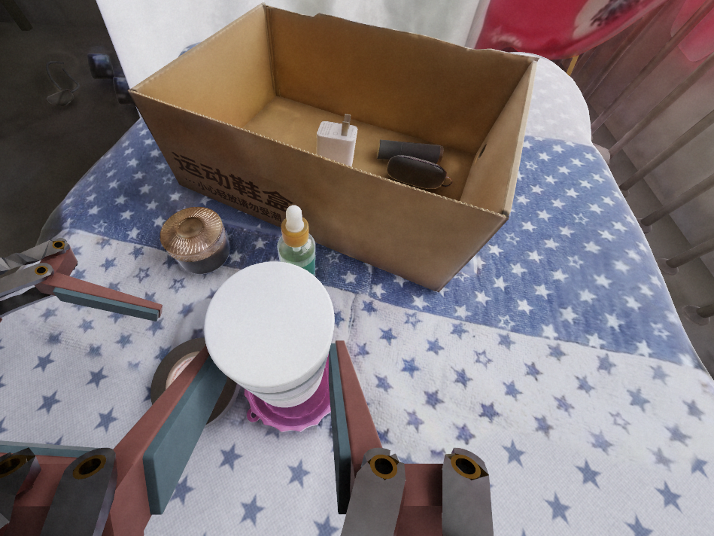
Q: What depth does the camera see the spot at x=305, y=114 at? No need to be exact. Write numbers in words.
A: Fifteen inches
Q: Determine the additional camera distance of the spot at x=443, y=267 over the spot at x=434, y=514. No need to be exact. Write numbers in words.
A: Seven inches
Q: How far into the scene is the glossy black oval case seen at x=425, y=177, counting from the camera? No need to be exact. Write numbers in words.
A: Thirteen inches
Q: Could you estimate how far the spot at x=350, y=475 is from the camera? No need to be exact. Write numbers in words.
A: Three inches
